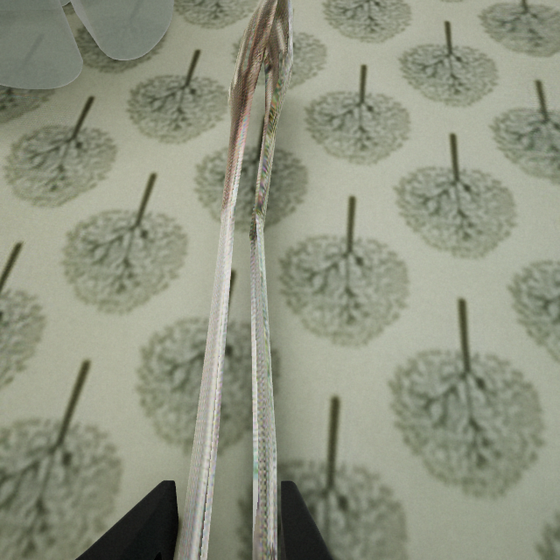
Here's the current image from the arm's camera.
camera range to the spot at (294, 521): 84 millimeters
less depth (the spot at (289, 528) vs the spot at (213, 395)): the spot at (289, 528)
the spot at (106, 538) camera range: 78 millimeters
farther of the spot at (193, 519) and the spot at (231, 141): the spot at (231, 141)
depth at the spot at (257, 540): 109 millimeters
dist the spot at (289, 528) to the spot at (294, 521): 3 millimeters
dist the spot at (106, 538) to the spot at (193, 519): 26 millimeters
